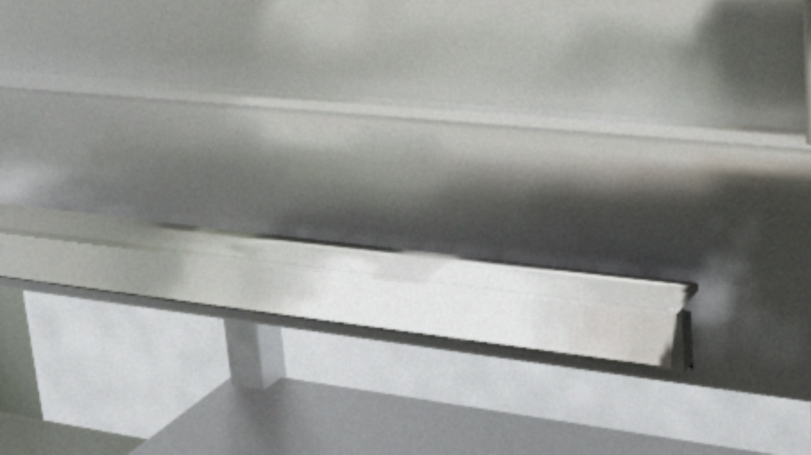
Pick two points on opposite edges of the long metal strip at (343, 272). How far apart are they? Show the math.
Real size ~ 4.0 cm
Edge pixels: (338, 324), (347, 244)
Size in the image = sqrt((347 - 338)**2 + (324 - 244)**2) = 81 px
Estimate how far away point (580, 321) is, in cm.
71.8
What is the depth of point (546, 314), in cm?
72.5
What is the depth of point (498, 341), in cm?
73.8
